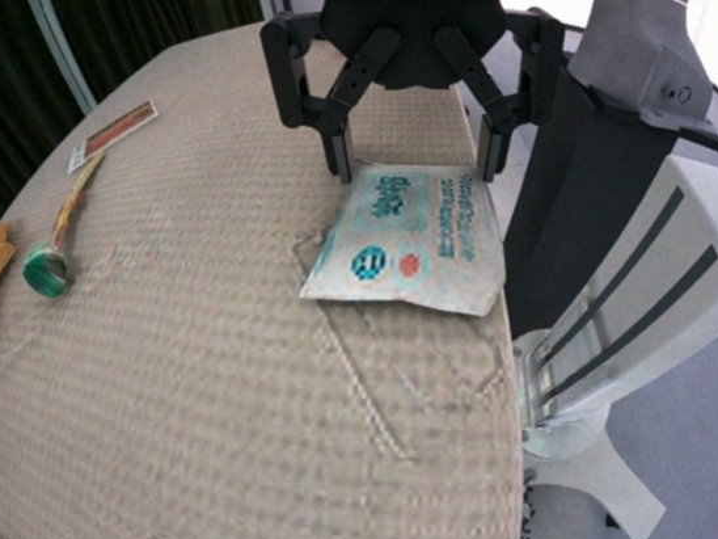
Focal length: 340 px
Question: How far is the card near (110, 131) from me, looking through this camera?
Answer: I'd say 34.9 cm.

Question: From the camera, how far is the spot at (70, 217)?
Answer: Roughly 25.2 cm.

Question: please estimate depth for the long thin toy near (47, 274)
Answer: Around 17.7 cm.

